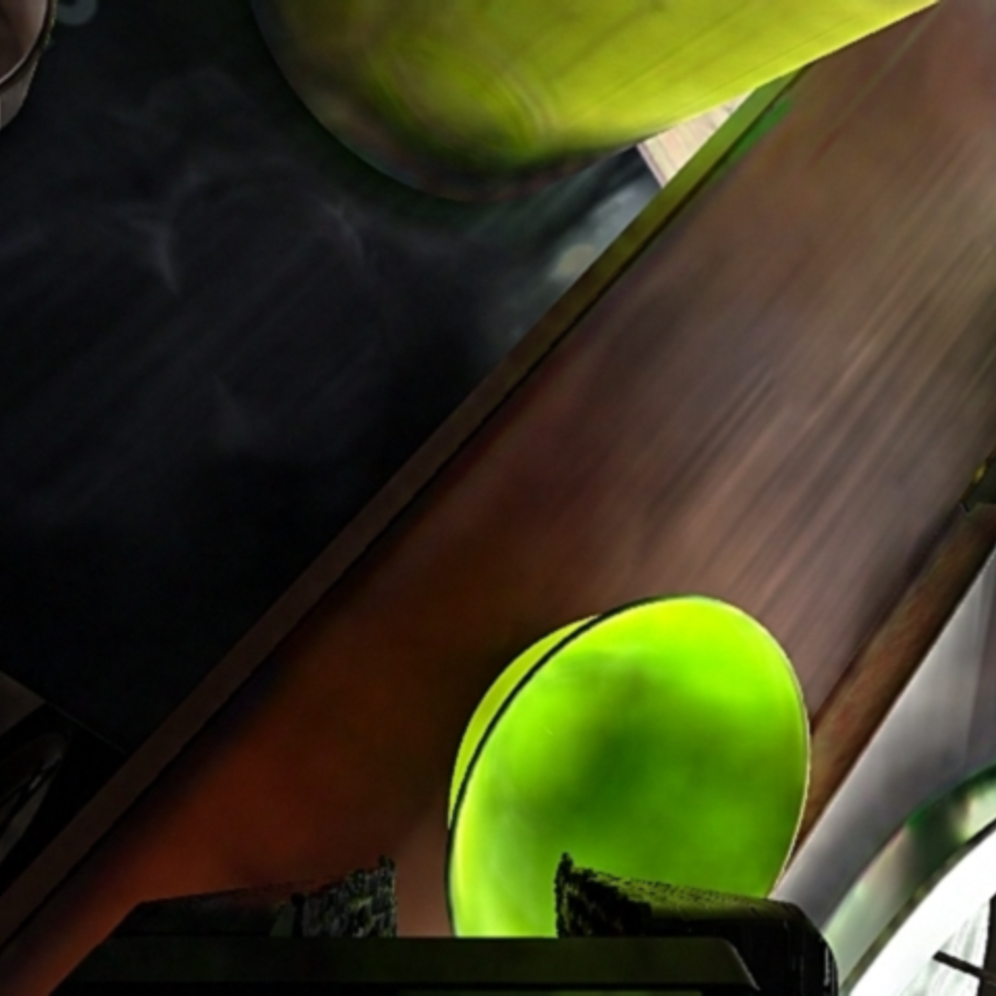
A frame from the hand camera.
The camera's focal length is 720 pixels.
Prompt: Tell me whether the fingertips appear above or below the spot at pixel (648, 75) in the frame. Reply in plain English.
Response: The fingertips appear below the spot at pixel (648, 75) in the frame.

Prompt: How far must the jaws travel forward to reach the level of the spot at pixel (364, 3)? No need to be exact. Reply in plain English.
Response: Around 7cm forward.

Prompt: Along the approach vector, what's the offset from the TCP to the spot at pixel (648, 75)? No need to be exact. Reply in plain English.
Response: It's 5cm.

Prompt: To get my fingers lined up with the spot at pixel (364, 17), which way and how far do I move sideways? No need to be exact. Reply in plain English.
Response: It comes to 4cm to the left.

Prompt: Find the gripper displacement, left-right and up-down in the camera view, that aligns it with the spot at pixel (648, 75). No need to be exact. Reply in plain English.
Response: 5cm to the right and 21cm up to line up with the spot at pixel (648, 75).

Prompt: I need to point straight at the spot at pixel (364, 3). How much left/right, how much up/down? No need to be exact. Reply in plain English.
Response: You'd go 4cm to the left and 24cm up.

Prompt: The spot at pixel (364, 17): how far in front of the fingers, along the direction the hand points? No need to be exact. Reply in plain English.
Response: 7cm in the pointing direction.

